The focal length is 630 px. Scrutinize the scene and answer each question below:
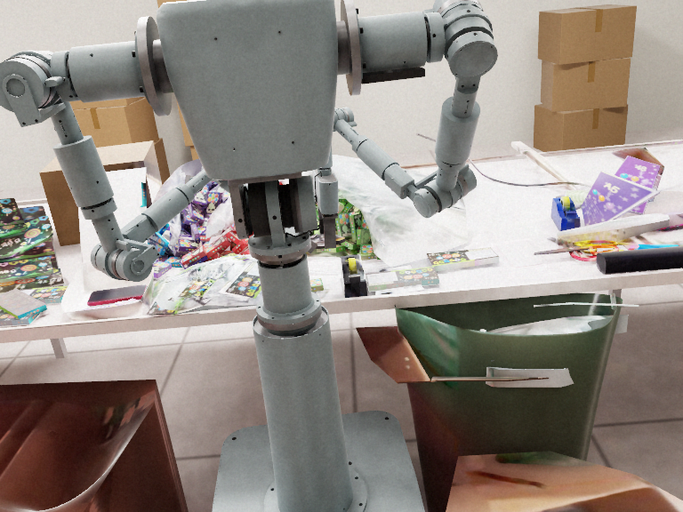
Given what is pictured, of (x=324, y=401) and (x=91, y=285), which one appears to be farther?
(x=91, y=285)

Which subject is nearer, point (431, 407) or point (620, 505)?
point (620, 505)

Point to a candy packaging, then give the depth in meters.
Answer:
(16,269), 1.883 meters

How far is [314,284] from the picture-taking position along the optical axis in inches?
67.20

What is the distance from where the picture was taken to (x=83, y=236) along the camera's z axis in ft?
6.022

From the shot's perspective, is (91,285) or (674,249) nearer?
(674,249)

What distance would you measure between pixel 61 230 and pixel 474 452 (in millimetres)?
1555

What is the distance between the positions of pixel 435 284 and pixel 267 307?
1.874 ft

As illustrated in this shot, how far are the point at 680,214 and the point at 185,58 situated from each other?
155.1 centimetres

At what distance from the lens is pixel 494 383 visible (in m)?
1.498

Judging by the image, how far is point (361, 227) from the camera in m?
1.902

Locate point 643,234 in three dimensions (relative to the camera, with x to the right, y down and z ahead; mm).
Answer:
(875, -63, 1812)

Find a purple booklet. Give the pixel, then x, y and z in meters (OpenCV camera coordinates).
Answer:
(603, 193), at (0.797, -0.191, 1.902)

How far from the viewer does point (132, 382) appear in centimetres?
175.3

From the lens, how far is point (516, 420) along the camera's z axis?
5.090ft

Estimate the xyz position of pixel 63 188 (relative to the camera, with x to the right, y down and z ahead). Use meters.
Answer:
(-0.946, -0.232, 2.129)

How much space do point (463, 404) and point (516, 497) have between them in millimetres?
246

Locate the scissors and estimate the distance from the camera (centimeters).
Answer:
(578,252), 174.1 centimeters

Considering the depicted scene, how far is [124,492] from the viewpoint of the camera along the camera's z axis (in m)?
1.503

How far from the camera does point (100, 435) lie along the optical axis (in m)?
1.710
